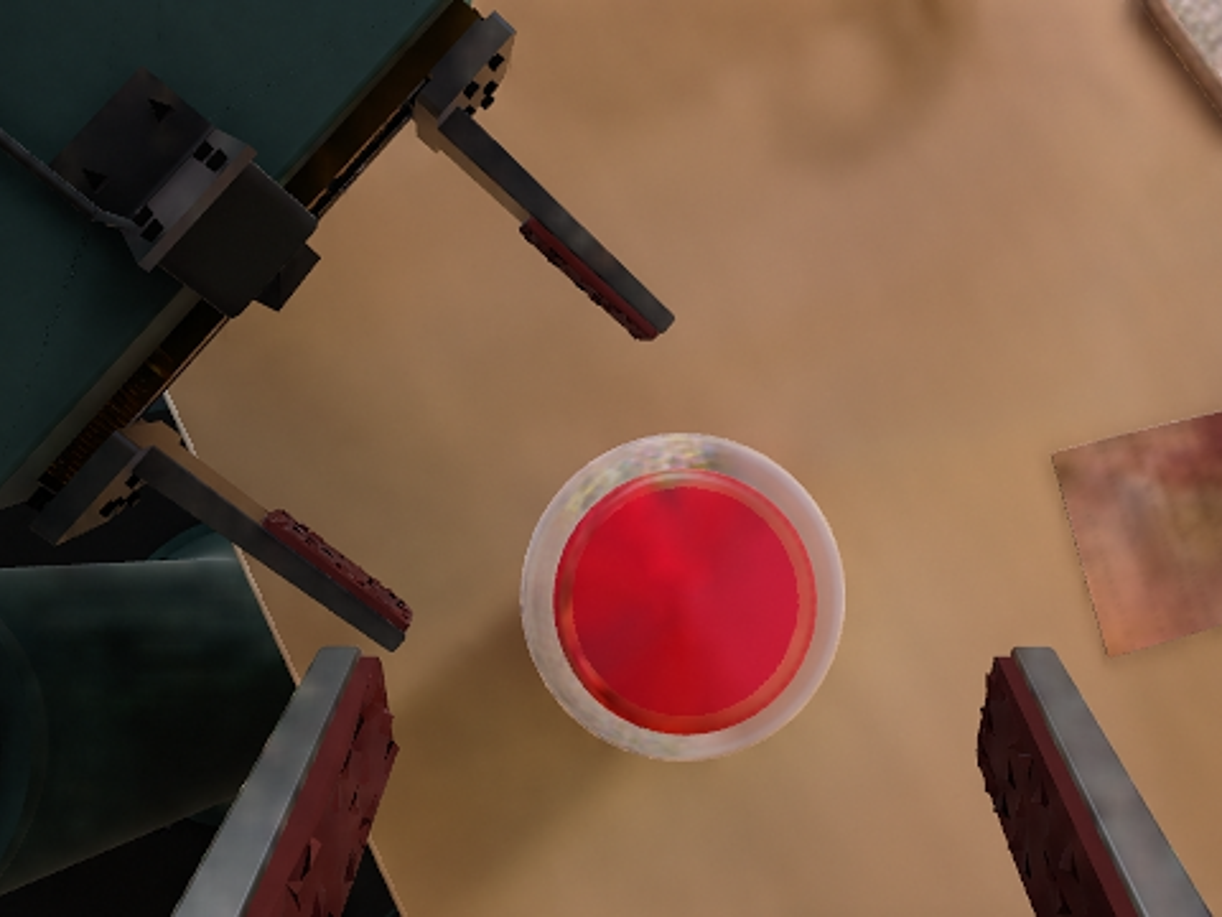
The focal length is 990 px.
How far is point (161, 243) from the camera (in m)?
0.165
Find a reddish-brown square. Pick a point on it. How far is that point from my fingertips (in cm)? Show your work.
Where the fingertips would meet: at (686, 705), depth: about 12.5 cm
Reddish-brown square: at (1192, 482), depth: about 33.4 cm
Forward = object depth - fingertip depth = 33.4 - 12.5 = 20.9 cm
Right of the fingertips: about 17.4 cm
Down from the fingertips: about -2.3 cm
Distance = sqrt(forward^2 + right^2 + down^2) = sqrt(20.9^2 + 17.4^2 + (-2.3)^2) = 27.3 cm
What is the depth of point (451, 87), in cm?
20.9
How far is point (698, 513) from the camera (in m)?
0.147
